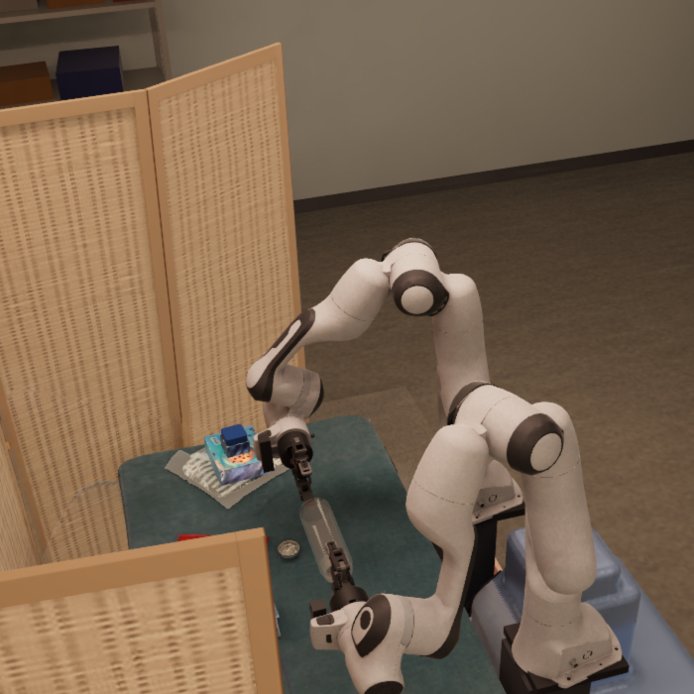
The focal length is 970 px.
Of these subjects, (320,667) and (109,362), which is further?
(109,362)

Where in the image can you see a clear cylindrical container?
(311,511)

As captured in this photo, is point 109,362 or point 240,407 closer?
point 109,362

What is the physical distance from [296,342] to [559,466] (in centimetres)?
68.6

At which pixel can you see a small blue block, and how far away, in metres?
(235, 436), 2.519 metres

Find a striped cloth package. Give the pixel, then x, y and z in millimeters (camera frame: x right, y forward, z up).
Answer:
(204,475), at (-374, 2551, -338)

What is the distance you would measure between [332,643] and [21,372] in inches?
48.66

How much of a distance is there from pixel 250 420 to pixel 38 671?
2044mm

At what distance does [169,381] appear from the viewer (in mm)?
2779

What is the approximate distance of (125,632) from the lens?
3.385 feet

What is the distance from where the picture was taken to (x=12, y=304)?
2442 millimetres

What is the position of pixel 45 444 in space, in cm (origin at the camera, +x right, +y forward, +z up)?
(-83.7, 268.6, -27.1)

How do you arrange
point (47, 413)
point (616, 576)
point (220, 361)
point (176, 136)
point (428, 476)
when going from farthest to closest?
1. point (220, 361)
2. point (47, 413)
3. point (176, 136)
4. point (616, 576)
5. point (428, 476)

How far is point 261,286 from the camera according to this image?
2850 mm

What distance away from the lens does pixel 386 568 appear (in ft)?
7.433

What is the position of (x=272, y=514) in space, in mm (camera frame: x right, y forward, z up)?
(-188, 2439, -420)

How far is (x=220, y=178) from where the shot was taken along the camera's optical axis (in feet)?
8.447

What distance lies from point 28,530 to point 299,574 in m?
0.925

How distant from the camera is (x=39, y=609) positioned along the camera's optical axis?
988 mm

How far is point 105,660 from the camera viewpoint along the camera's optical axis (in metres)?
1.047
